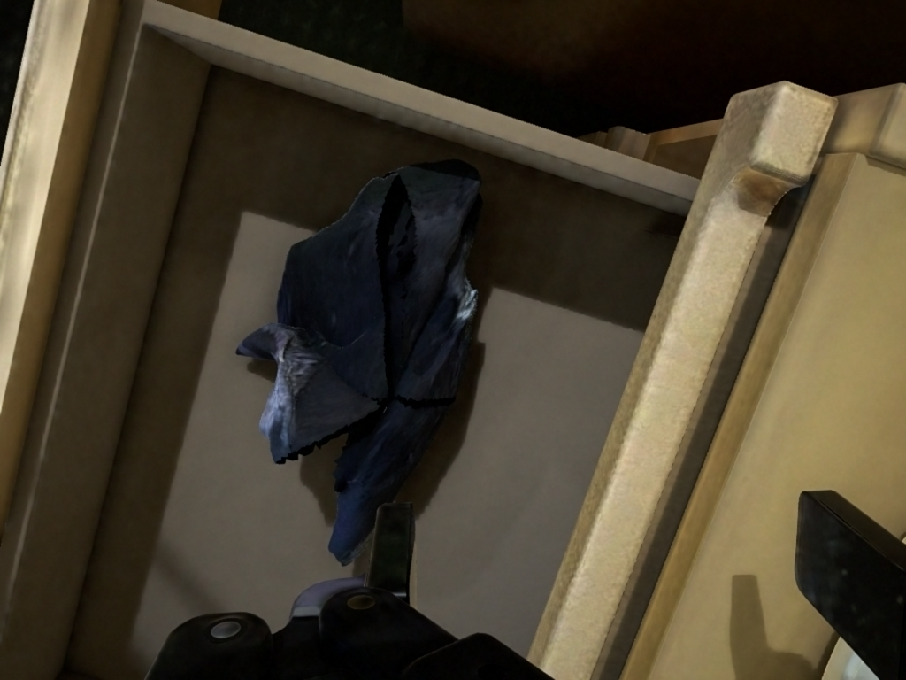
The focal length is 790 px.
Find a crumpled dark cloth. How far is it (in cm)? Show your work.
Pixel: (383, 268)
Edge pixels: (303, 455), (458, 159)
Span in pixels = sqrt((458 - 303)^2 + (455 - 159)^2) = 334 px
True span: about 13.6 cm
Depth = focal length * true span / span in pixels = 790 * 13.6 / 334 = 32.2 cm
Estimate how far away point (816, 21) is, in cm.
39.3
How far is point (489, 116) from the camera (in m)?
0.280
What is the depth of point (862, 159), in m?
0.205
